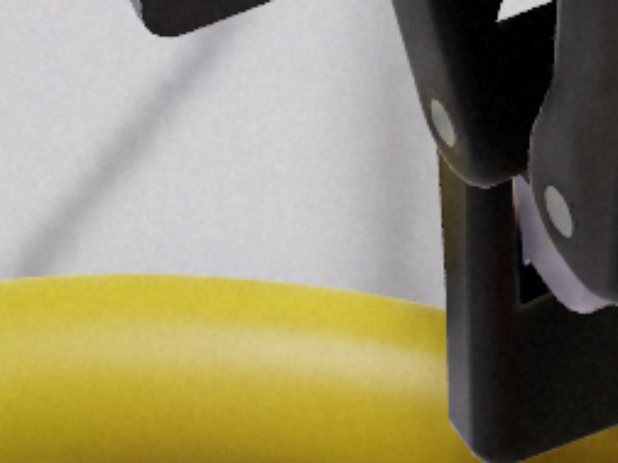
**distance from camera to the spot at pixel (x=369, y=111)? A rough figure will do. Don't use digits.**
fifty-one centimetres

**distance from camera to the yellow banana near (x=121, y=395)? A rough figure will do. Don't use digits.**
forty-two centimetres

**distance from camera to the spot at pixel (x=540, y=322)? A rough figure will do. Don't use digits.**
twenty-seven centimetres

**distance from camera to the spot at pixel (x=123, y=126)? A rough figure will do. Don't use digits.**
fifty-one centimetres

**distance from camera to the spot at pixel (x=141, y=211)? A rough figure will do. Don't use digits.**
forty-nine centimetres

